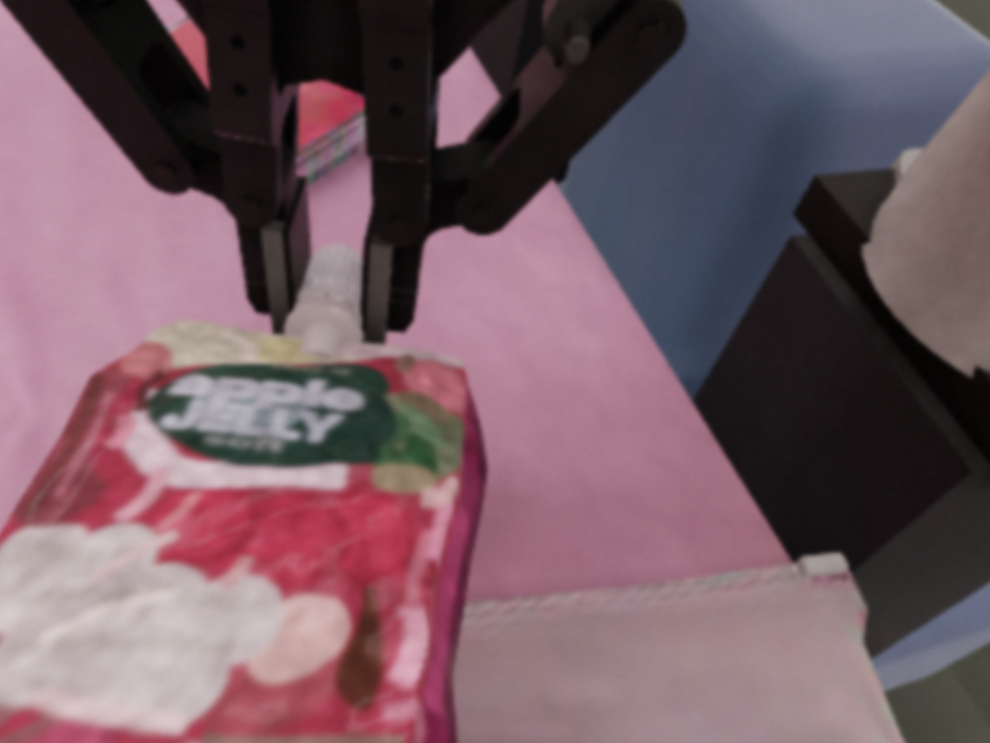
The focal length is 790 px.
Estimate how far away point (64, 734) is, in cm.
13.6
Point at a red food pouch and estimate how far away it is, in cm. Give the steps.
Location: (217, 574)
Endpoints: (9, 519), (462, 608)
Size in the image = sqrt((462 - 9)^2 + (608 - 519)^2) = 462 px
True size ≈ 9.2 cm
Depth = focal length * true size / size in the image = 790 * 9.2 / 462 = 15.7 cm
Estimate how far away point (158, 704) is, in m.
0.13
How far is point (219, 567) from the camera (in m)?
0.14
